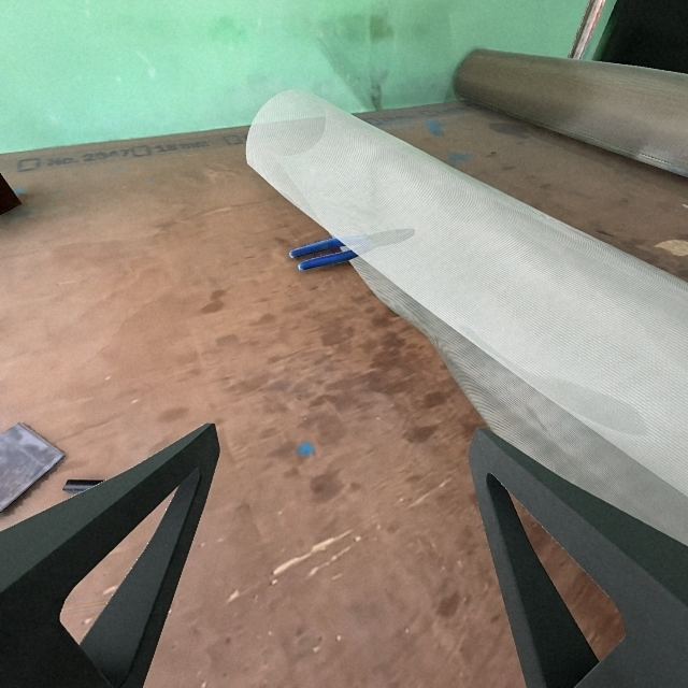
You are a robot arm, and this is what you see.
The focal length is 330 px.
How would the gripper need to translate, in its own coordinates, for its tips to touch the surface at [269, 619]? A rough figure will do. Left by 2 inches / down by 8 inches / forward by 1 inch
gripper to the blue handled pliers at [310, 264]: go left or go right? Left
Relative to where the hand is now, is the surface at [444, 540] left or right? Right
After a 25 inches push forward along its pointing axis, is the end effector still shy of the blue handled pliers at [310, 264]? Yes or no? No
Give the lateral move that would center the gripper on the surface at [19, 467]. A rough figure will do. Left by 11 inches
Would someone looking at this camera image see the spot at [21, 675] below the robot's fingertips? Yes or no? Yes
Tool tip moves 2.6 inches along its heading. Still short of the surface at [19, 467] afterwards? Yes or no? Yes
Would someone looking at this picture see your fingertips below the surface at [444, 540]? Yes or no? No
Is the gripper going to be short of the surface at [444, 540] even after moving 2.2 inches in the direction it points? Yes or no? Yes
